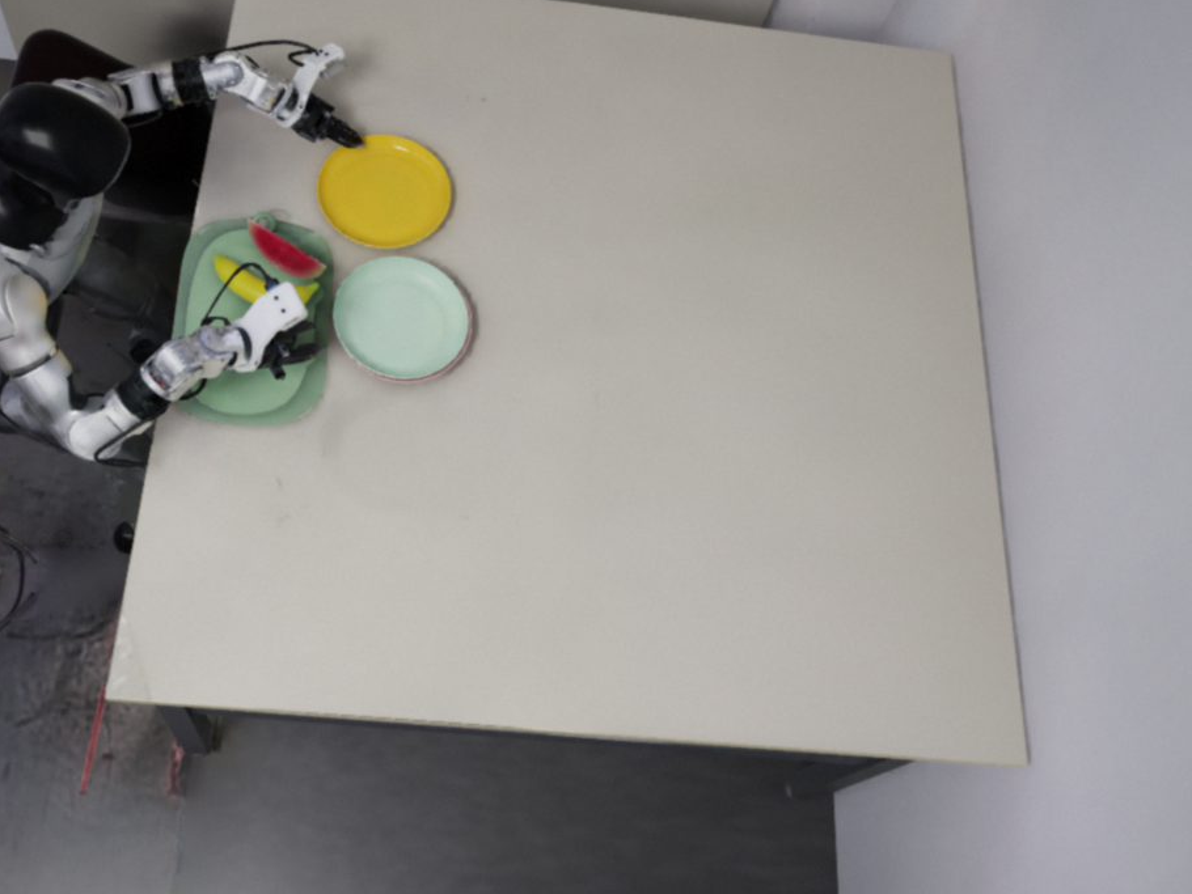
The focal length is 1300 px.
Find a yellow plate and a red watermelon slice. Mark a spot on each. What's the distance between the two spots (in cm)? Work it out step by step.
Yellow plate: pixel (411, 203), depth ≈ 194.9 cm
Red watermelon slice: pixel (278, 258), depth ≈ 185.4 cm
Gap in the image plane ≈ 20.4 cm
Depth gap = 194.9 - 185.4 = 9.5 cm
Straight-line distance = √(gap in the image plane² + depth gap²) = √(20.4² + 9.5²) = 22.5 cm
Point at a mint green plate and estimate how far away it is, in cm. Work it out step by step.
Location: (427, 314)
Edges: (332, 318), (468, 318)
Size in pixels = 468 - 332 = 136 px
Real size ≈ 19.3 cm
Depth = focal length · real size / size in pixels = 1300 · 19.3 / 136 = 184.5 cm
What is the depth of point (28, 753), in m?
2.282
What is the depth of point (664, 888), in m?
2.330
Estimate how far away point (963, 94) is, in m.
2.182
